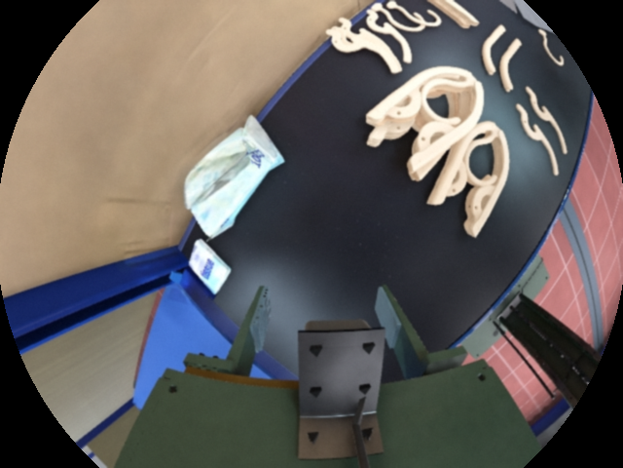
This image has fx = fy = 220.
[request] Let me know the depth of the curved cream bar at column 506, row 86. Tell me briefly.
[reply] Maybe 151 millimeters.
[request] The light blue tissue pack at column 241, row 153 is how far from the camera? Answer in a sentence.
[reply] The camera is 211 millimeters from the light blue tissue pack at column 241, row 153.
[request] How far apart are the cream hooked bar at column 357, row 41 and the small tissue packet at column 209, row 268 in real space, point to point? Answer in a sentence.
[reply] My estimate is 351 millimeters.
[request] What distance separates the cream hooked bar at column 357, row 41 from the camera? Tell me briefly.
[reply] Maybe 188 millimeters.
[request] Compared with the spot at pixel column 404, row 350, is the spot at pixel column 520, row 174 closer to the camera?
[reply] No.
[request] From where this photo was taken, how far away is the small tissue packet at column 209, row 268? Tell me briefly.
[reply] Roughly 269 millimeters.
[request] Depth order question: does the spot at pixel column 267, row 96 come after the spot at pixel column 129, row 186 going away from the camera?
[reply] Yes.
